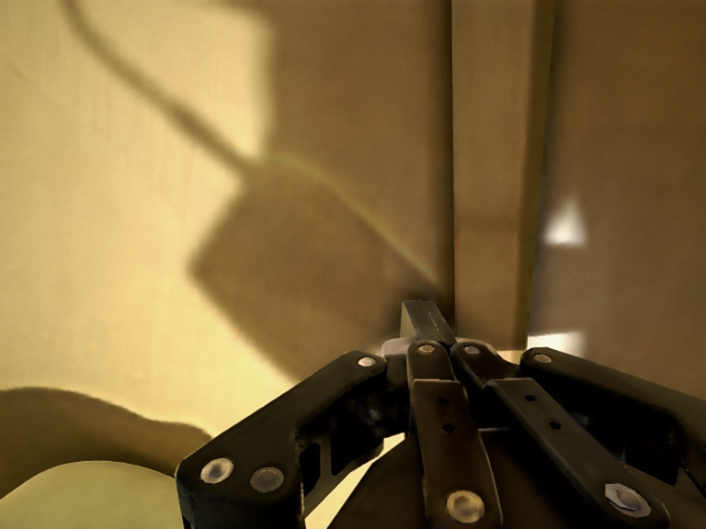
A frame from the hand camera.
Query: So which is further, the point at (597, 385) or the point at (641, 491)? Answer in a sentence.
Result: Checking the point at (597, 385) against the point at (641, 491), the farther from the camera turns out to be the point at (597, 385).
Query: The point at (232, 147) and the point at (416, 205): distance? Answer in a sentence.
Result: The distance from the point at (232, 147) to the point at (416, 205) is 74 mm.
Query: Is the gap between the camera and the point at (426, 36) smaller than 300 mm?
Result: Yes
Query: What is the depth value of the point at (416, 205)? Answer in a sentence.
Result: In camera coordinates, the point at (416, 205) has a depth of 160 mm.
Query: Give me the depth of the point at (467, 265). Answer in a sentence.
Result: In this image, the depth of the point at (467, 265) is roughly 156 mm.
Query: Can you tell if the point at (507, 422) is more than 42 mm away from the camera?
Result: Yes
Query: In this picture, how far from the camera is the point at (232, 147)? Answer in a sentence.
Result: The z-distance from the camera to the point at (232, 147) is 169 mm.
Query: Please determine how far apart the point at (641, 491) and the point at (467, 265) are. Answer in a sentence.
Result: As the crow flies, the point at (641, 491) to the point at (467, 265) is 93 mm.
